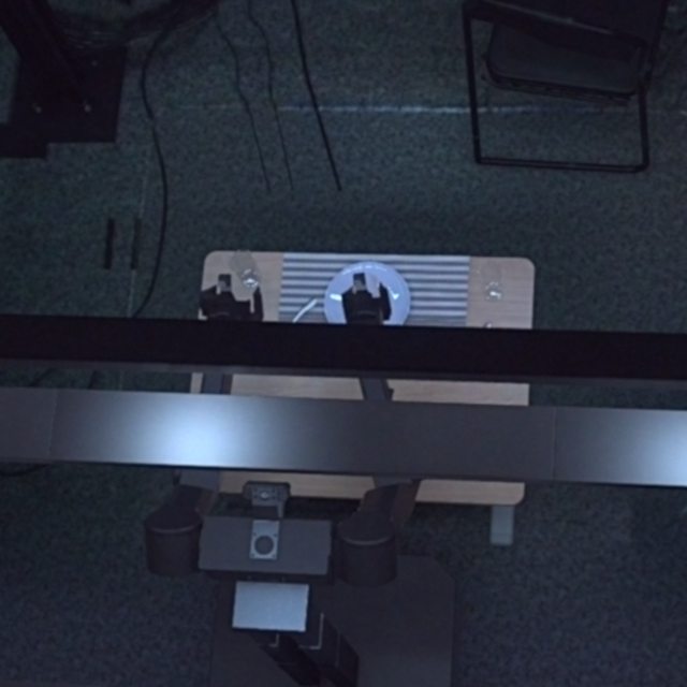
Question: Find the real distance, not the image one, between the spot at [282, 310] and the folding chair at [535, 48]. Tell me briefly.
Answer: Estimated: 1.08 m.

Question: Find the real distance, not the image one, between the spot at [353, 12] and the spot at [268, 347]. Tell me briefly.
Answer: Estimated: 3.14 m.

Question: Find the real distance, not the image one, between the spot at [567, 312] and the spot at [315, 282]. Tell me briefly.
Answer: Estimated: 0.95 m.

